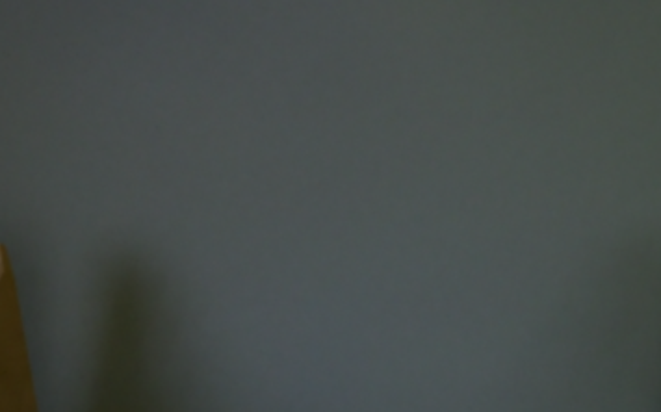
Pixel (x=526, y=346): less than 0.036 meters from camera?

no

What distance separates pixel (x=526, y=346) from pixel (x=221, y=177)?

0.036 meters

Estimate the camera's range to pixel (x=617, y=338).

0.082 meters

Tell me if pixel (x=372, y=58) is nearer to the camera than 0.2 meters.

yes

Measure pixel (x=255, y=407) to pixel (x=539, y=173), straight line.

0.037 meters

